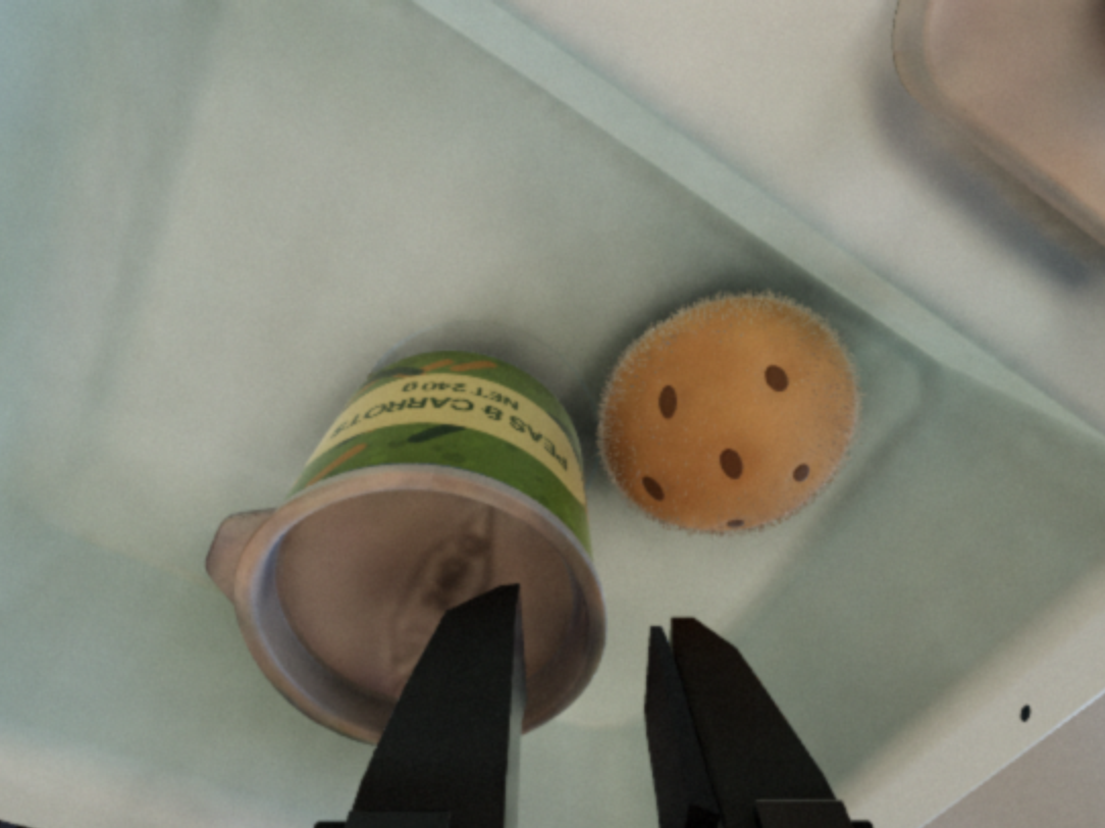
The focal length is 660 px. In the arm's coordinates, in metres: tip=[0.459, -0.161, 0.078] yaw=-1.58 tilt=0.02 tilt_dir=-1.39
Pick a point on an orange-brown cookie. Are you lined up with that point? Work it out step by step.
Orange-brown cookie: pixel (761, 443)
Going straight down, the gripper lands at: (583, 616)
Offset right in the image ≈ 0.037 m
Offset up in the image ≈ 0.022 m
Image right, in the arm's axes = (cos(yaw), sin(yaw)) = (cos(-1.58), sin(-1.58)) = (-0.009, -1.000)
Image up, in the arm's axes = (-sin(yaw), cos(yaw)) = (1.000, -0.009)
Move = offset right × image right + offset up × image up = 0.037 × (-0.009, -1.000) + 0.022 × (1.000, -0.009) = (0.022, -0.037) m
New position = tip + move = (0.459, -0.161) + (0.022, -0.037) = (0.481, -0.198) m
Length of the move = √(0.022² + (-0.037)²) = 0.043 m
Lined up (within 0.02 m)? 0.043 ≥ 0.02, so no
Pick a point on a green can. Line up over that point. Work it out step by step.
Green can: pixel (378, 423)
Going straight down, the gripper lands at: (583, 616)
Offset right in the image ≈ -0.037 m
Offset up in the image ≈ 0.031 m
Image right, in the arm's axes = (cos(yaw), sin(yaw)) = (cos(-1.58), sin(-1.58)) = (-0.009, -1.000)
Image up, in the arm's axes = (-sin(yaw), cos(yaw)) = (1.000, -0.009)
Move = offset right × image right + offset up × image up = -0.037 × (-0.009, -1.000) + 0.031 × (1.000, -0.009) = (0.031, 0.037) m
New position = tip + move = (0.459, -0.161) + (0.031, 0.037) = (0.490, -0.124) m
Length of the move = √(0.031² + 0.037²) = 0.048 m
Lined up before moving (within 0.02 m)? 0.048 ≥ 0.02, so no
